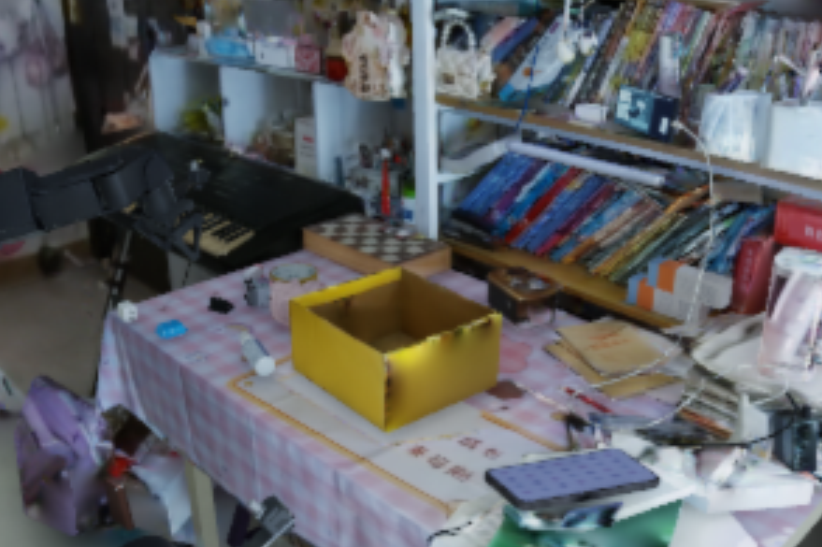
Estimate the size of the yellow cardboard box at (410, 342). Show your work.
Real size ≈ 30.4 cm
Edges: (304, 375), (502, 315)
Size in pixels = √((502 − 304)² + (375 − 315)²) = 207 px
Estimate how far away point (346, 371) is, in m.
1.237
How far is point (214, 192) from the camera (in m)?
2.081
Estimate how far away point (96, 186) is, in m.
1.398
